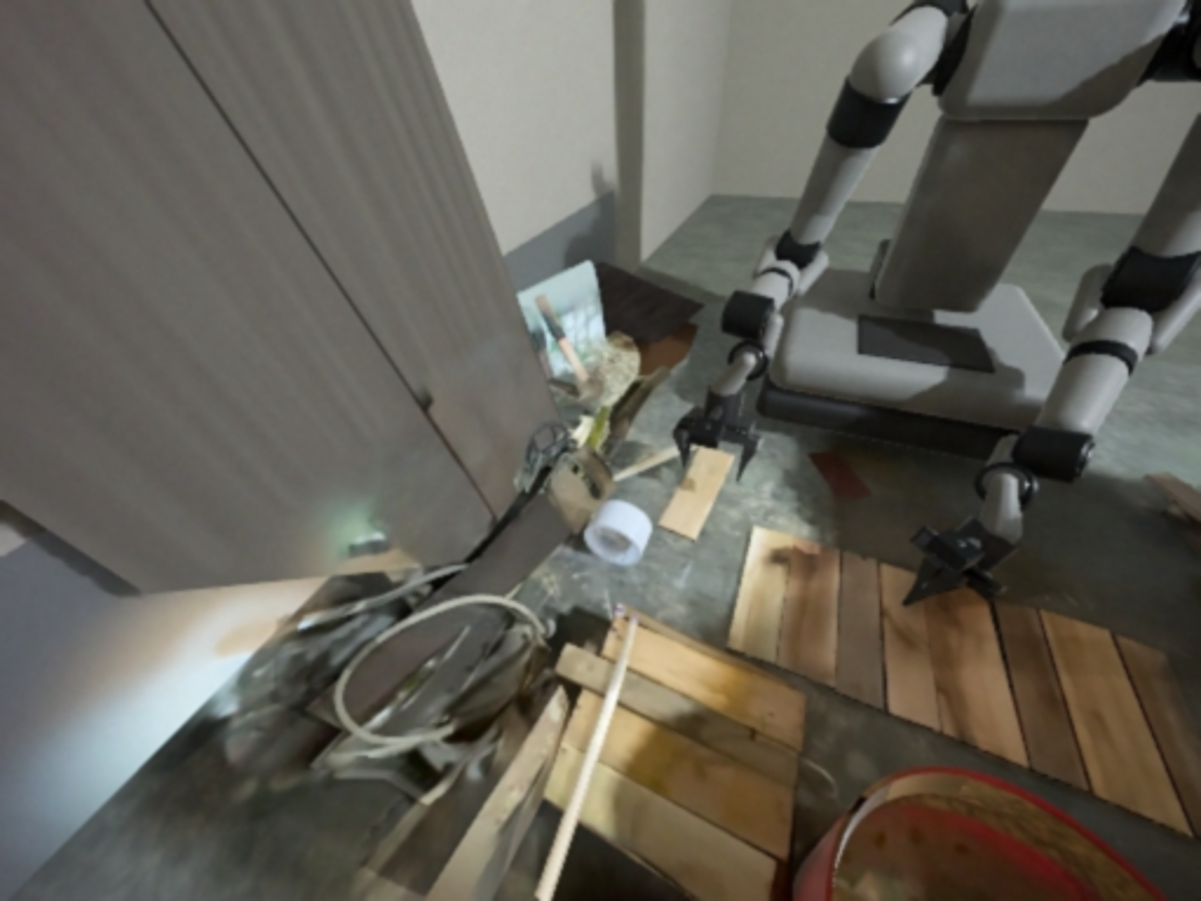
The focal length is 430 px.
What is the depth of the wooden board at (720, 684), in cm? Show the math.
Physical size: about 5.4 cm
Edges: (709, 708), (730, 664)
Size in pixels = sqrt((730 - 709)^2 + (708 - 664)^2) = 49 px
Distance = focal length * physical size / size in pixels = 430 * 5.4 / 49 = 47.4 cm
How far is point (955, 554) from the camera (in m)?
0.488
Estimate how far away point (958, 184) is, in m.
0.654
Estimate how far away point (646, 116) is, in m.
1.351
